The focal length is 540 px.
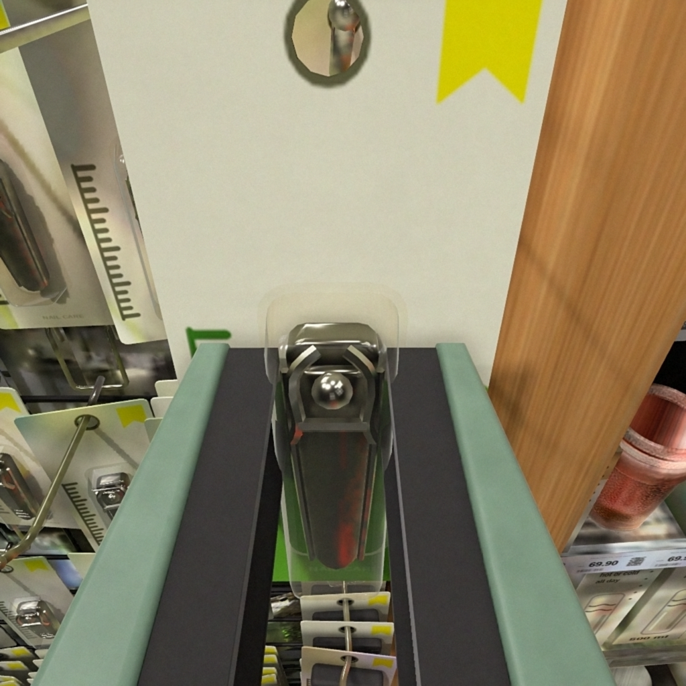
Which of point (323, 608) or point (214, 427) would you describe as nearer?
point (214, 427)

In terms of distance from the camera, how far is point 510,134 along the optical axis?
0.221 ft

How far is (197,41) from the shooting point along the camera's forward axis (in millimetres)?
61

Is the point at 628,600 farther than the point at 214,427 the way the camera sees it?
Yes

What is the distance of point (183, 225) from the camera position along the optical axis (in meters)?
0.074

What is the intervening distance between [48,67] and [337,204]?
0.124m

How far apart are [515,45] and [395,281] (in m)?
0.033

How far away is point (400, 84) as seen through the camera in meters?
0.064

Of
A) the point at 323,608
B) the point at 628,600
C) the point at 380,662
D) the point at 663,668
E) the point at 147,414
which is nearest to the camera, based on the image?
the point at 147,414

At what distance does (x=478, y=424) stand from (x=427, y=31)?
0.152ft

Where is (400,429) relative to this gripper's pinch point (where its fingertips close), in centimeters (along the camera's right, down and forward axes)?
(0.9, 0.1, -1.8)

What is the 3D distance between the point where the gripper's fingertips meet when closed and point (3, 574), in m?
0.347

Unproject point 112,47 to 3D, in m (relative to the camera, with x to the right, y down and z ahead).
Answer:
(-0.026, -0.034, 0.062)

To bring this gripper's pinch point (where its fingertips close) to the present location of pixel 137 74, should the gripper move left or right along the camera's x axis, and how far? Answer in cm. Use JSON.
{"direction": "left", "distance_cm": 2.2}

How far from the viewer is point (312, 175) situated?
0.070m

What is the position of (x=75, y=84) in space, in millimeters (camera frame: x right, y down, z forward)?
(-75, -73, 152)

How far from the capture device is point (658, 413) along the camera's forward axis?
1.720 feet

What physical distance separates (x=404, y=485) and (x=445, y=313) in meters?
0.031

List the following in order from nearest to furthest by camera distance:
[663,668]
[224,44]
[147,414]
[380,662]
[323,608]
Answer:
[224,44] → [147,414] → [380,662] → [323,608] → [663,668]

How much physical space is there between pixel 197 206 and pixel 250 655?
5.6 cm

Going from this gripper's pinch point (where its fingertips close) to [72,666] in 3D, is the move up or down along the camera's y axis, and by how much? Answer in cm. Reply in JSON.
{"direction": "down", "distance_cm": 1.7}

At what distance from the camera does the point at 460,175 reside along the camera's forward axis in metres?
0.070

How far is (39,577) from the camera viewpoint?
339mm

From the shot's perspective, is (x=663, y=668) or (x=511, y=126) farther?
(x=663, y=668)

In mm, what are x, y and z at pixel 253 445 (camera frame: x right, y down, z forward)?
(-11, 13, 66)

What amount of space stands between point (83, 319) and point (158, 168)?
17.0cm

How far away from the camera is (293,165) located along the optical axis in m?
0.070
